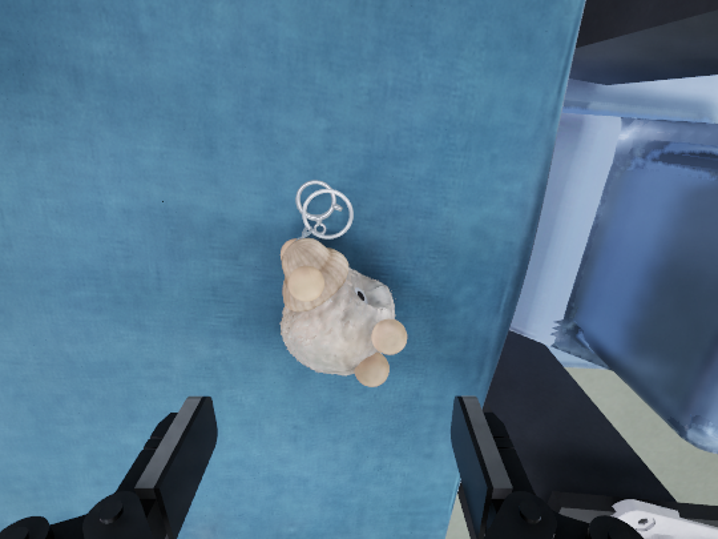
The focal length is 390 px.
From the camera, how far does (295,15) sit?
0.618 feet

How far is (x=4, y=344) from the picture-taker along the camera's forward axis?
253mm

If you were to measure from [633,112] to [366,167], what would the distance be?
1.691 ft

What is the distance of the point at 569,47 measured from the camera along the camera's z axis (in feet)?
0.645

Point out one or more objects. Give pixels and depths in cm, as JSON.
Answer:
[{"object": "beige plush keychain", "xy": [323, 306], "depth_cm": 18.9}]

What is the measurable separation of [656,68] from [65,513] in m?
0.657

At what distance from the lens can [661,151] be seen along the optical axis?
13.05 inches

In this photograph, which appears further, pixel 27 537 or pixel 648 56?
pixel 648 56

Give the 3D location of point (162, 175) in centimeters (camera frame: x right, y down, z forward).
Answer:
(-10.8, -5.2, 21.5)

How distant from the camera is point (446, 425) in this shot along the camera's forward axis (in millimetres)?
289

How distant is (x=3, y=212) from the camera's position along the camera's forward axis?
22.1 cm

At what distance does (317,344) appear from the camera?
0.186 meters

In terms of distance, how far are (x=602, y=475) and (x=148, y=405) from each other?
1.306ft

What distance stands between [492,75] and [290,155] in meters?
0.114

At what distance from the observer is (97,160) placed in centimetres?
21.1

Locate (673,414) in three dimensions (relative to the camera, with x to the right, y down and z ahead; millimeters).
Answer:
(234, 108, 291)

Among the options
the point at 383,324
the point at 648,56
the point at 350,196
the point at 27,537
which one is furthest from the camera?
the point at 648,56

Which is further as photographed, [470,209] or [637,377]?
[637,377]
